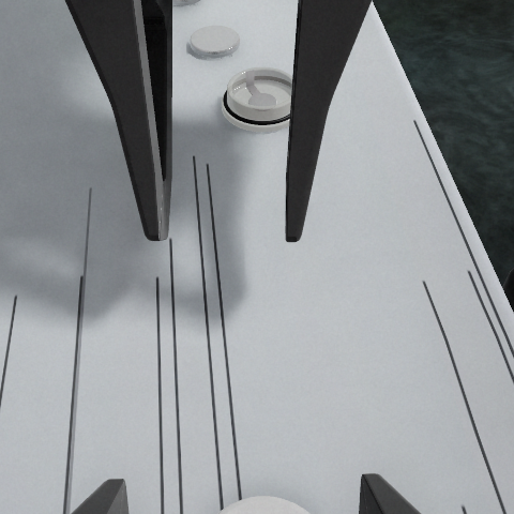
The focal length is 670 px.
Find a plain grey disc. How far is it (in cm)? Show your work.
Location: (224, 38)
Edges: (189, 41), (239, 41)
Span in the image = 239 - 189 = 50 px
Real span ~ 2.0 cm
Depth = focal length * real span / span in the image = 670 * 2.0 / 50 = 26.8 cm
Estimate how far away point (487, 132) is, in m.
0.944
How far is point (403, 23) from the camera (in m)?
1.135
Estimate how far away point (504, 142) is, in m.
0.929
